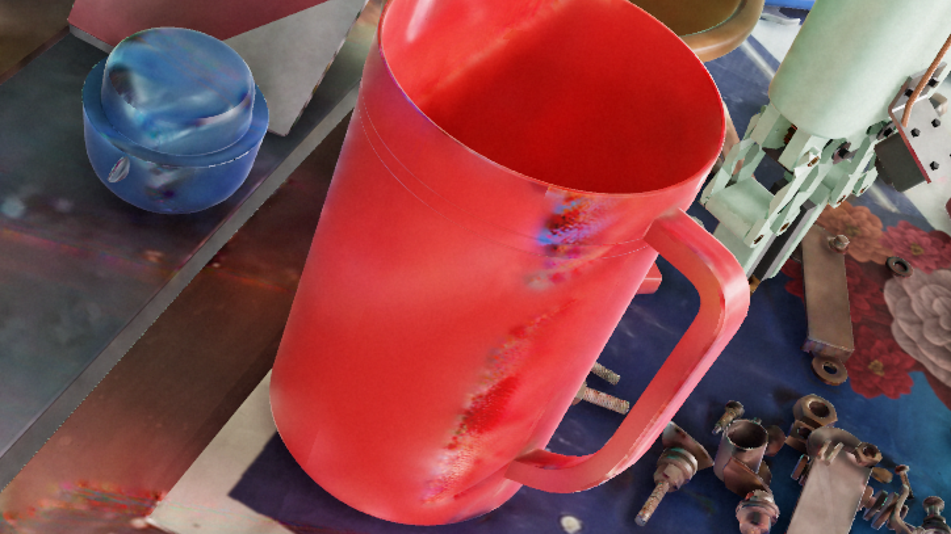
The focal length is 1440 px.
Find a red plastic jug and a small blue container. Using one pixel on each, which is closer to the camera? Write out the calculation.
Red plastic jug: pixel (562, 84), depth ≈ 55.6 cm
Small blue container: pixel (172, 83), depth ≈ 64.5 cm
Comparison: 55.6 < 64.5
Closer: red plastic jug
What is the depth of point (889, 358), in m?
0.721
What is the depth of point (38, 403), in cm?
59.5
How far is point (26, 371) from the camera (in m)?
0.605
